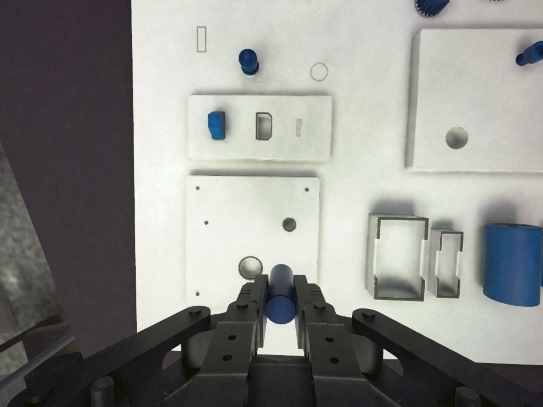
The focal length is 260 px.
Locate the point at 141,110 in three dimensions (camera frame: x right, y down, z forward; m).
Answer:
(-0.110, -0.079, 0.221)

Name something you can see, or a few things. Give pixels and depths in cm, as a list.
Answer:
- blue small block (216, 129): 19.8 cm
- small blue fastener (532, 51): 18.2 cm
- large blue cylinder (505, 286): 19.4 cm

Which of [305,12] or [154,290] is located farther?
[154,290]

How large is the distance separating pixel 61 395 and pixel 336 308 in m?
0.202

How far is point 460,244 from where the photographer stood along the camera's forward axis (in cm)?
20.8

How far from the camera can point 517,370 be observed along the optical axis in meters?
0.232

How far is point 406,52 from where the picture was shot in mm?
211

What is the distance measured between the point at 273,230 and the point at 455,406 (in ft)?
0.524

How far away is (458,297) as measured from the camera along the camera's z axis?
0.210m

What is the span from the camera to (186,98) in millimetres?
219

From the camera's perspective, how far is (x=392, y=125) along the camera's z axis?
0.706 ft

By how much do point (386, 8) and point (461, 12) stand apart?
5.9 cm

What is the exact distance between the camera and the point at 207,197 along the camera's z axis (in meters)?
0.215

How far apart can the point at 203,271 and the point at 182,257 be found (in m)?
0.025

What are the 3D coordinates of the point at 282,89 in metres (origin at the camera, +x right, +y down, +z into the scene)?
(0.009, -0.095, 0.216)

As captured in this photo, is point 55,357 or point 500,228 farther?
point 55,357

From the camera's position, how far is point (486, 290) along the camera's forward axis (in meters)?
0.208

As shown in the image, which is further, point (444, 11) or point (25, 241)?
point (25, 241)
